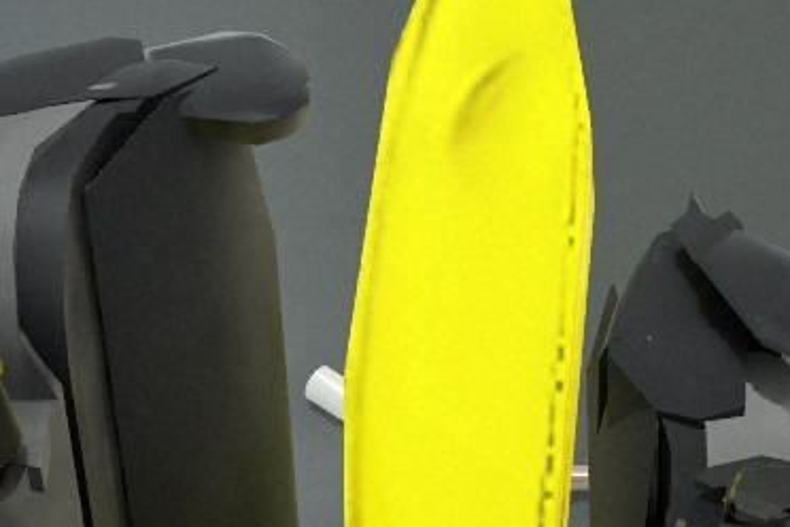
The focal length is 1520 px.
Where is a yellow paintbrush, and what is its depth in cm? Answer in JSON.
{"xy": [427, 421], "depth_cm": 11.8}
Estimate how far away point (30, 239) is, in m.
0.081
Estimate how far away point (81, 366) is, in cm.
8.4
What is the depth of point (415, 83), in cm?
13.0
